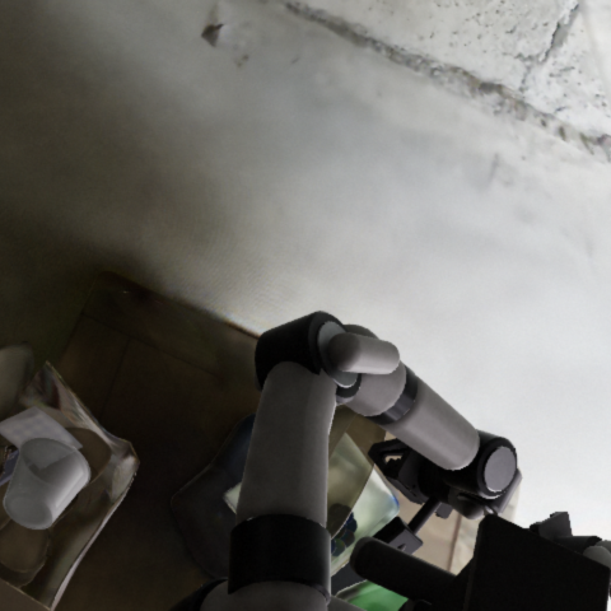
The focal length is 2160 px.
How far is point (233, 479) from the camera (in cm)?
261.8
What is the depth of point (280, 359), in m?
1.962
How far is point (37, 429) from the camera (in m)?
2.498
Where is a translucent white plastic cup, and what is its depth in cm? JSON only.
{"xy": [41, 457], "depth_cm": 239.6}
